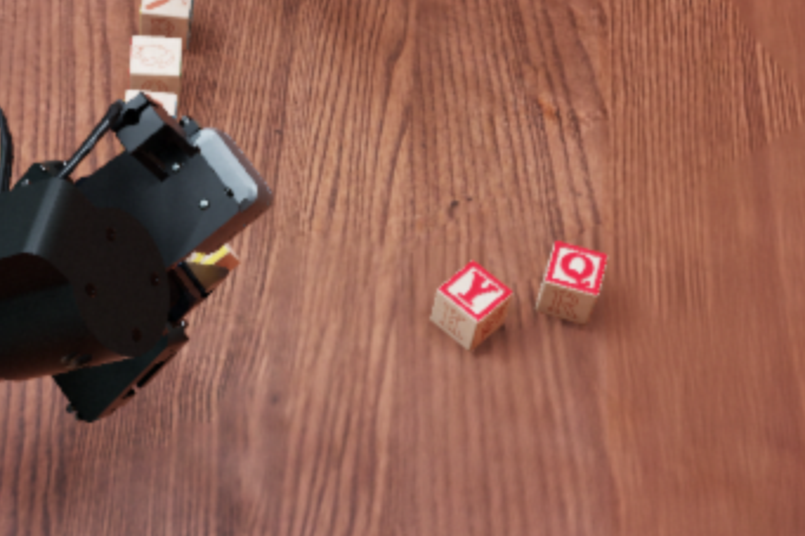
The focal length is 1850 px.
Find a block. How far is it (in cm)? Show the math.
Pixel: (470, 317)
Edges: (448, 333), (494, 276)
Apparent size = √((494 - 448)² + (333 - 276)²) = 73 px
Real size ≈ 3.9 cm
Depth = focal length × real size / apparent size = 1850 × 3.9 / 73 = 98.8 cm
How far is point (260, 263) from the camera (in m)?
1.04
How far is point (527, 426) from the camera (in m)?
0.98
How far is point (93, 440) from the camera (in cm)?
96.6
